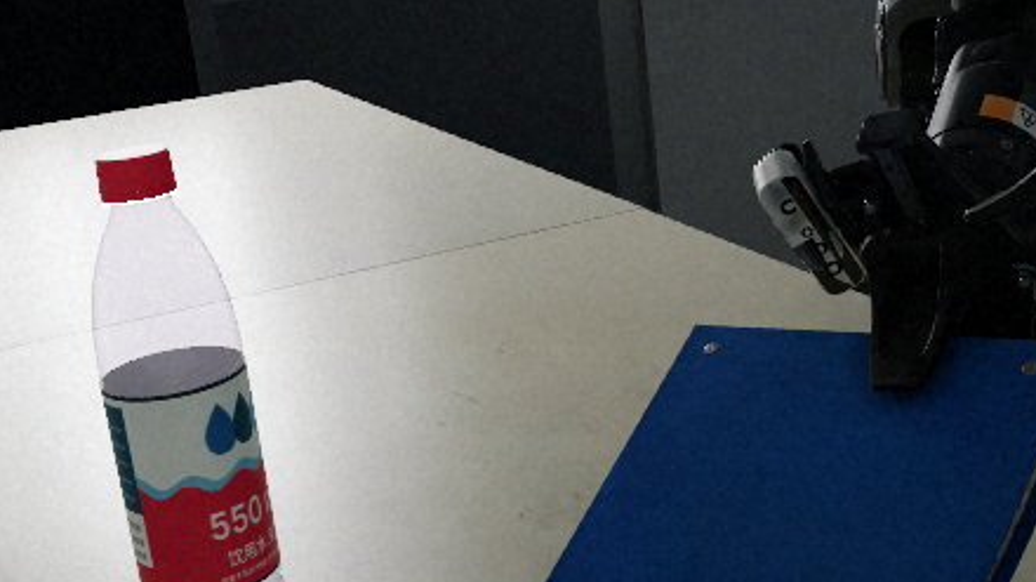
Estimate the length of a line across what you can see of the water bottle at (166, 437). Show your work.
Real span ~ 6.1 cm
Endpoints: (113, 448), (256, 420)
Span in the image = sqrt((256 - 113)**2 + (448 - 420)**2) = 146 px
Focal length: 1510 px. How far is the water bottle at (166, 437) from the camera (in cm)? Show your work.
Distance from the camera = focal length * real span / span in the image = 1510 * 6.1 / 146 = 63.1 cm
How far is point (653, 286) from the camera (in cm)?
113.1
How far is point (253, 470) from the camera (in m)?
0.647
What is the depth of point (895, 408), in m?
0.602
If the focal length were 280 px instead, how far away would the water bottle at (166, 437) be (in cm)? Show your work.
Distance from the camera = focal length * real span / span in the image = 280 * 6.1 / 146 = 11.7 cm
